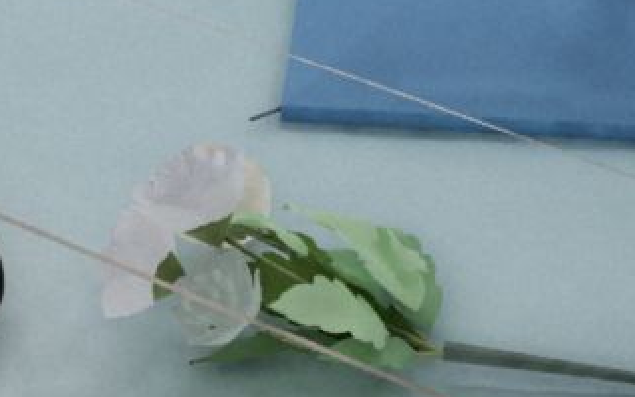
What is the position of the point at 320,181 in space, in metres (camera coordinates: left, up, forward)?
(-0.002, 0.008, 0.935)

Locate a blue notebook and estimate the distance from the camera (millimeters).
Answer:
(376, 28), 1020 millimeters

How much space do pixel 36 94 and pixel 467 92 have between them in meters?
0.219

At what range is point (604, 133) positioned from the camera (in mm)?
960

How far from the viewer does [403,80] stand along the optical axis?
3.226 feet

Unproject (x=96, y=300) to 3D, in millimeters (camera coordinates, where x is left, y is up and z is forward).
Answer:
(99, -46, 867)

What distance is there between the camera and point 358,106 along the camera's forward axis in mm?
965

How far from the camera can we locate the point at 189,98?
3.243 ft

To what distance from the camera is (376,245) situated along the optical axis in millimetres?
834

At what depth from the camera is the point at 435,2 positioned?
104.0 cm

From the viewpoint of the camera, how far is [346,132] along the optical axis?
38.07 inches

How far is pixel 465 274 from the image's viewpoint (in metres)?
0.882
